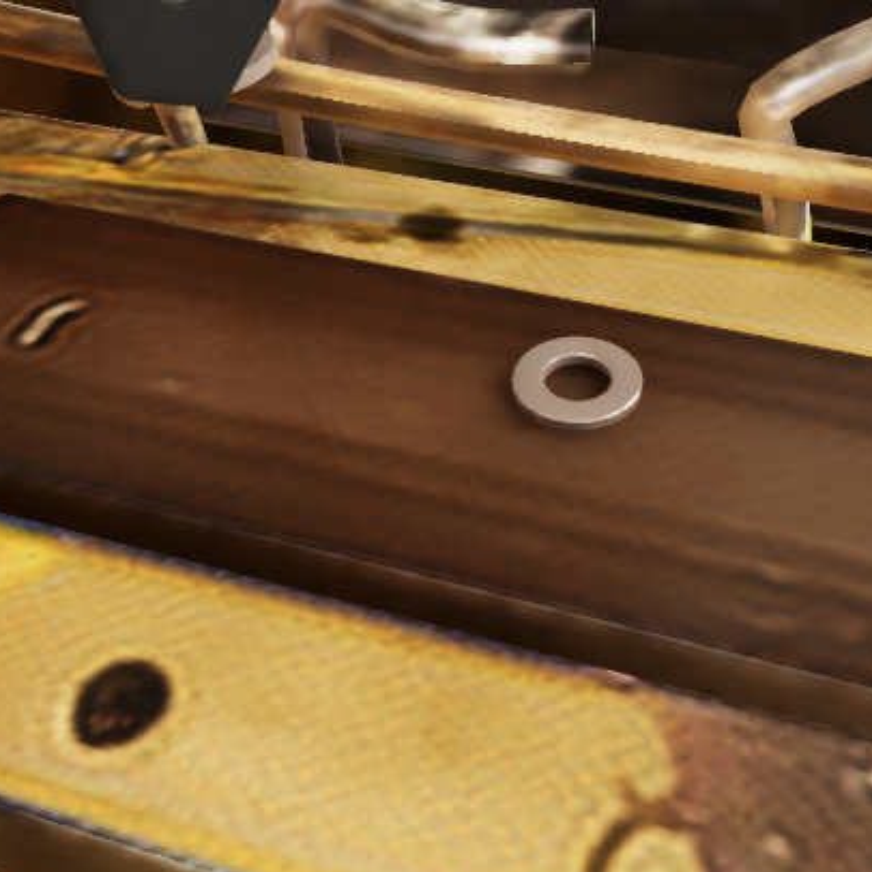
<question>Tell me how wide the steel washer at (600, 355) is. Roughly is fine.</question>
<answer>The steel washer at (600, 355) has a width of 1 inch.</answer>
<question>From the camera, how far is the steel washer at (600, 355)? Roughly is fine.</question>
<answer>The depth of the steel washer at (600, 355) is 7 inches.</answer>
